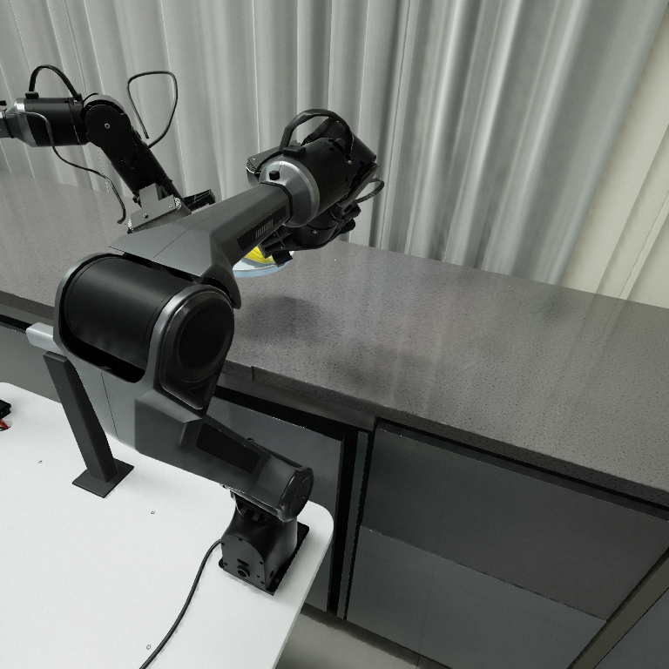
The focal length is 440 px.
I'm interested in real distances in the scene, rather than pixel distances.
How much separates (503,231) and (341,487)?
67.2 centimetres

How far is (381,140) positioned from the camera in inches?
40.14

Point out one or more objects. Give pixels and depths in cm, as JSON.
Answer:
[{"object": "dark grey furniture", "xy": [599, 565], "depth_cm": 68.5}]

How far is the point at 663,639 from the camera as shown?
70.9 cm

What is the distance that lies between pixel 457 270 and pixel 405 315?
10.73 inches

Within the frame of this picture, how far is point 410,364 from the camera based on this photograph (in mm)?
738

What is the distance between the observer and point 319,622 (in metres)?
1.168

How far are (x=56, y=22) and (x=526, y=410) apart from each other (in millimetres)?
1546

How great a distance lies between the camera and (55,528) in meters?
0.578

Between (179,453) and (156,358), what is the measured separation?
0.111m

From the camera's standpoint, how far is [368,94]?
976 millimetres

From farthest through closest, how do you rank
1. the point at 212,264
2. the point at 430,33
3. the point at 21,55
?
the point at 21,55, the point at 430,33, the point at 212,264

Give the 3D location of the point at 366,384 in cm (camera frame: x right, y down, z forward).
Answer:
(5.0, 7.8, 68.9)

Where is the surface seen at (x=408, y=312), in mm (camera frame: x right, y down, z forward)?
(149, -45, 882)

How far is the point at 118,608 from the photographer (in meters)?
0.503

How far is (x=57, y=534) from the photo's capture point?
1.875ft

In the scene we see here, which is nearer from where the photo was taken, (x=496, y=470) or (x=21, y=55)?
(x=496, y=470)

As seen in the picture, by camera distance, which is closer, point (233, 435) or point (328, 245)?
point (233, 435)
